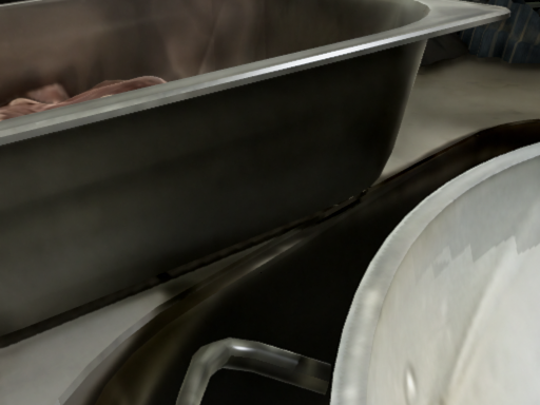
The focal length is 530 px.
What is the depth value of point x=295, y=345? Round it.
11in
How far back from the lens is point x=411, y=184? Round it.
12in
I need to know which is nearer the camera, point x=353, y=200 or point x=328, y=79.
point x=328, y=79
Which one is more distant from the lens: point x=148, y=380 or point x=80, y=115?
point x=148, y=380
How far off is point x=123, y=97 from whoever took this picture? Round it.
7in
